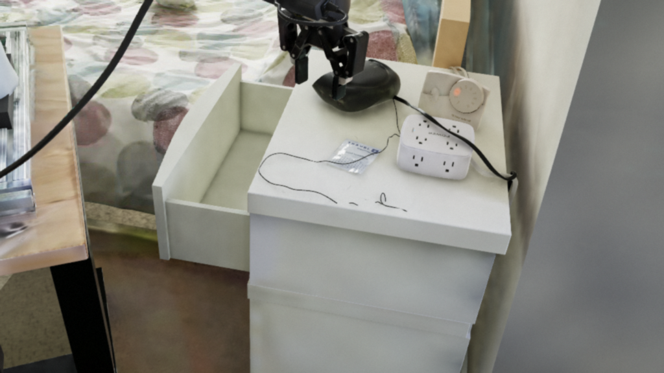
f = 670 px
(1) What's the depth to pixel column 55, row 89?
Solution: Pixel column 55, row 89 is at a depth of 104.4 centimetres.
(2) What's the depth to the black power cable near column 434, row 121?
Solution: The black power cable near column 434, row 121 is at a depth of 99.4 centimetres.
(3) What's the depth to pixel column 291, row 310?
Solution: Pixel column 291, row 310 is at a depth of 104.9 centimetres.
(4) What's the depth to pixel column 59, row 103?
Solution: Pixel column 59, row 103 is at a depth of 101.6 centimetres.
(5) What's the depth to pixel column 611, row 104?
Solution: Pixel column 611, row 104 is at a depth of 80.6 centimetres.
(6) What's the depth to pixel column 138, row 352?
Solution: Pixel column 138, row 352 is at a depth of 151.8 centimetres.
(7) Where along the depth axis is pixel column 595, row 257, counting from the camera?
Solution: Judging by eye, pixel column 595, row 257 is 94.2 centimetres from the camera.
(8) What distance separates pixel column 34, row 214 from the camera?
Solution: In this image, the depth of pixel column 34, row 214 is roughly 79.1 centimetres.
